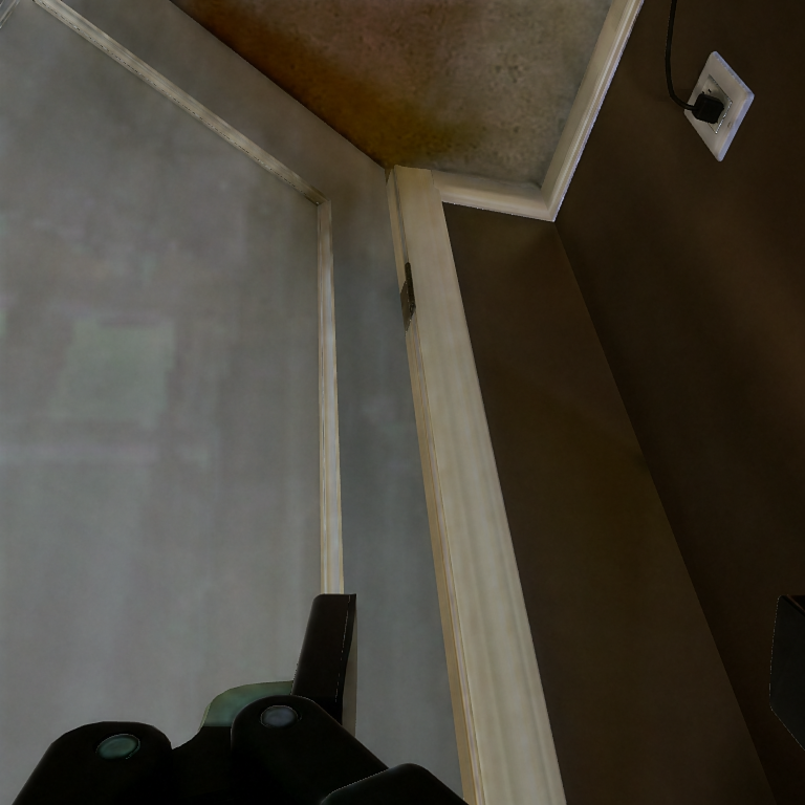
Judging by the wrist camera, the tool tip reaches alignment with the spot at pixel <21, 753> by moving down.
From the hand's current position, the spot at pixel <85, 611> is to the left.
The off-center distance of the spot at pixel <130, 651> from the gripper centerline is 7.1 inches to the left.
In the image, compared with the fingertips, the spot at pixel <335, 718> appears lower.
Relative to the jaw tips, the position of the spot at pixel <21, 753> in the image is lower.
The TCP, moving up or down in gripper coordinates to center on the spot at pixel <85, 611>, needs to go 6.1 inches down.
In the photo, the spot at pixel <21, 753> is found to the left of the gripper.
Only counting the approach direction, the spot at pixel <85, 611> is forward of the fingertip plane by 13.4 inches.
